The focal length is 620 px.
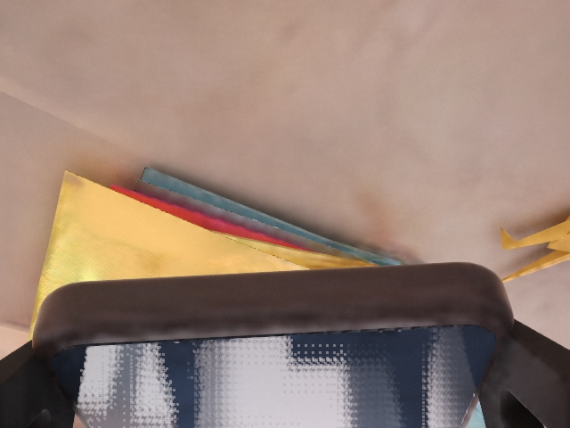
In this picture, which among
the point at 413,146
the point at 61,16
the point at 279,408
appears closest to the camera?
the point at 279,408

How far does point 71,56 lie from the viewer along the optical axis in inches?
7.59

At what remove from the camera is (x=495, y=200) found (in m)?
0.256

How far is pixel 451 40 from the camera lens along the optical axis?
0.195 metres

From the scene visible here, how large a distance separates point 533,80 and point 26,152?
0.588ft

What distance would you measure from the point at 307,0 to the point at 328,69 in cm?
2.6

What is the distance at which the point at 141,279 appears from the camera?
0.324 feet

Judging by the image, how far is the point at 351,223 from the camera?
0.864 feet

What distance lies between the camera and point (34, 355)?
0.097 meters

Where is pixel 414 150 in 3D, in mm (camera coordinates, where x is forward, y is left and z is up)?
(232, -49, 24)

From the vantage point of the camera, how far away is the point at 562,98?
21.6 centimetres

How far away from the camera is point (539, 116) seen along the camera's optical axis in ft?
0.728

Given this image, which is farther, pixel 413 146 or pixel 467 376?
pixel 413 146

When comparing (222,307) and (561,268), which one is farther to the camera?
(561,268)

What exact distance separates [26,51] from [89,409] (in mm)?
125

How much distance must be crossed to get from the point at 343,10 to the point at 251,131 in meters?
0.056

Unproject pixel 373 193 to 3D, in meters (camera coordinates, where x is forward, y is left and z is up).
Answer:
(0.249, -0.036, 0.008)
